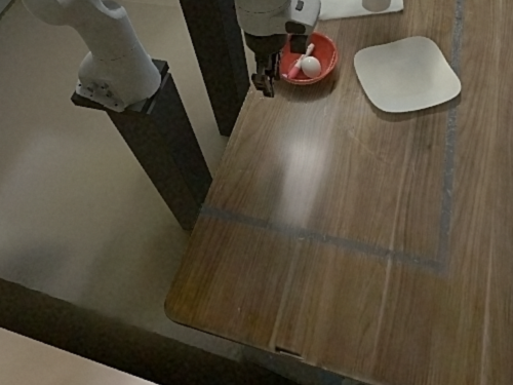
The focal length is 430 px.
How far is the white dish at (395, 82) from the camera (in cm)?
102.9
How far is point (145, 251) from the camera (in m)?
1.813
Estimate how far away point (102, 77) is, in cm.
101.2
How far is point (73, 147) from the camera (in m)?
2.148
